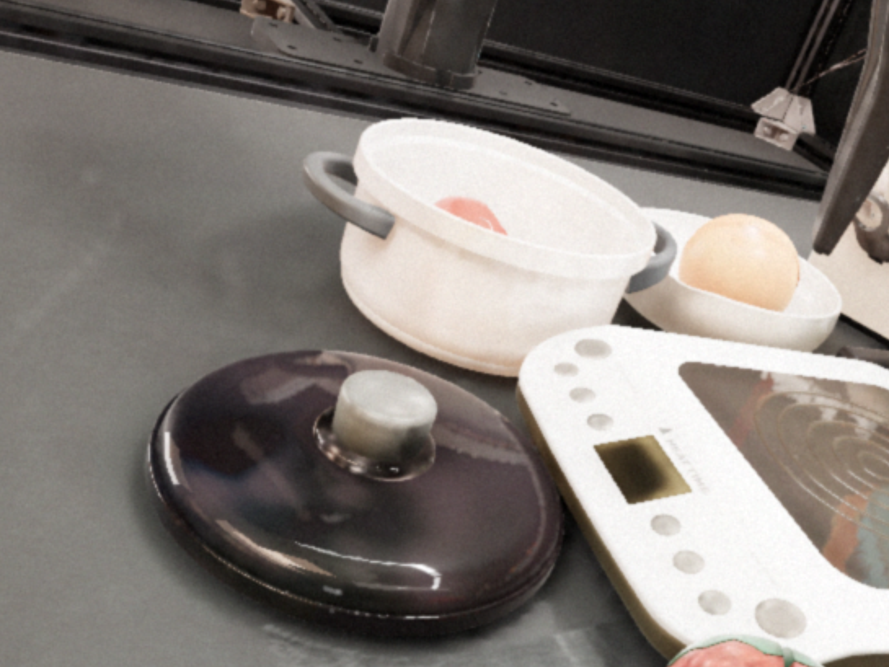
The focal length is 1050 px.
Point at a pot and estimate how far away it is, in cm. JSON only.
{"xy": [604, 238], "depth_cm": 43.3}
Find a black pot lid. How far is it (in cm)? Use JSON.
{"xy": [418, 498], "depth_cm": 27.2}
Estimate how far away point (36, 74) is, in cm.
48.1
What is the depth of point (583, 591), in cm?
29.1
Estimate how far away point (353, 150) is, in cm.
54.3
